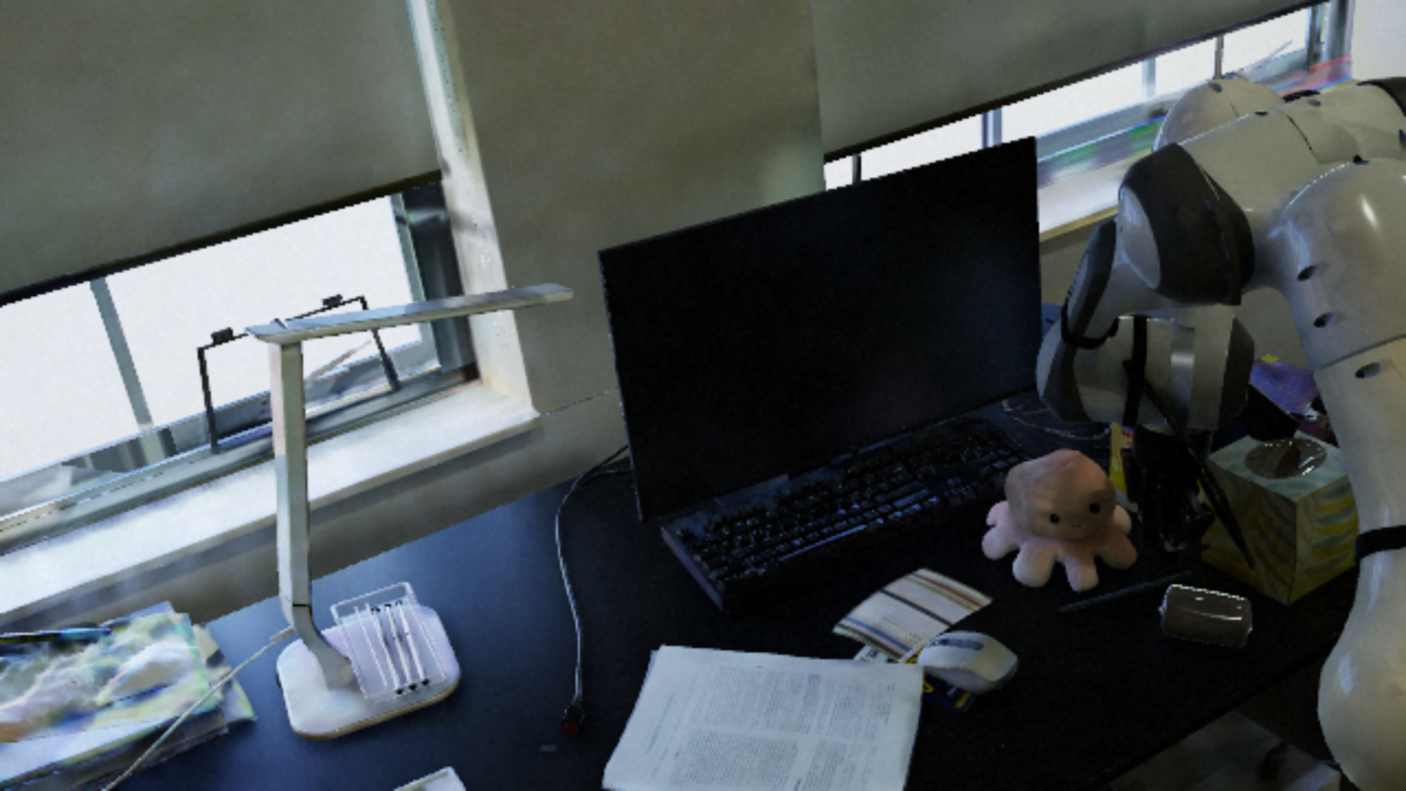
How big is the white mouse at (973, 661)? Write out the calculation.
Physical size ≈ 9.3 cm
Edges: (929, 641), (1010, 678)
Size in pixels = sqrt((1010 - 929)^2 + (678 - 641)^2) = 89 px
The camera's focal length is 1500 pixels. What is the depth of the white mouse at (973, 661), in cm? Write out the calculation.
Depth = focal length * physical size / size in pixels = 1500 * 9.3 / 89 = 156.7 cm
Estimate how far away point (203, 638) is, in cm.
169.1
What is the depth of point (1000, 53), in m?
2.246
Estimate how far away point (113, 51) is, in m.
1.631
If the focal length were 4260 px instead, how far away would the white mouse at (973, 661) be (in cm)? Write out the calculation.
Depth = focal length * physical size / size in pixels = 4260 * 9.3 / 89 = 445.1 cm
